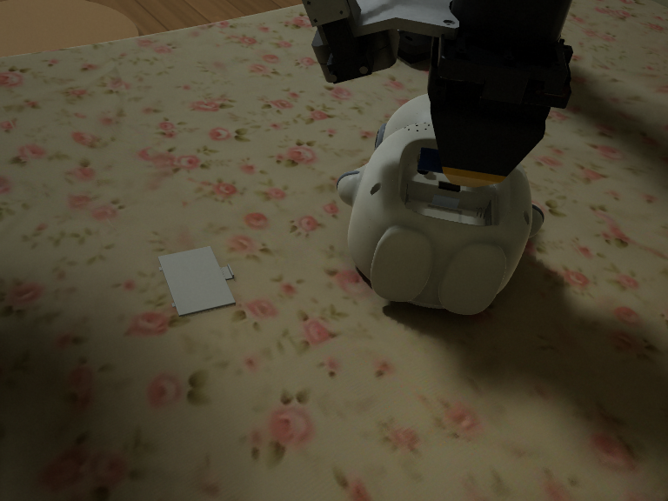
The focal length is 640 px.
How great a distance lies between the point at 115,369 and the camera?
0.37m

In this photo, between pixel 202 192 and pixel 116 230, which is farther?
pixel 202 192

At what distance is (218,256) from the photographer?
44.4 centimetres

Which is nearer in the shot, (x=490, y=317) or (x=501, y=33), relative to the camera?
(x=501, y=33)

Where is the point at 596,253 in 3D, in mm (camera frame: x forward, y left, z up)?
(498, -203, -2)

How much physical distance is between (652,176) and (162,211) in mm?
441

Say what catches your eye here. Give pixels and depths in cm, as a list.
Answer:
- white battery cover (203,283): 42.1 cm

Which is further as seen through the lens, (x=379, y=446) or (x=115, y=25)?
(x=115, y=25)

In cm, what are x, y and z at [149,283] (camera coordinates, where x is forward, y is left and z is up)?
(41.7, 12.0, -2.1)

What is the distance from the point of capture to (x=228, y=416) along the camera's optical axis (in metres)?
0.35

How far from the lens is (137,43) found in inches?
26.03

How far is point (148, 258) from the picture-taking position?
433 millimetres

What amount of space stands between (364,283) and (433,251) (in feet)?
0.22

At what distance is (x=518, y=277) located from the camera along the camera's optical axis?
46.9 cm

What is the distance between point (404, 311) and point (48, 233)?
0.25 meters

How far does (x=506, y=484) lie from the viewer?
34.3 cm

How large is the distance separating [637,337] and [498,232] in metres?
0.14

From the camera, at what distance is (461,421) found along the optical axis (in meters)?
0.37
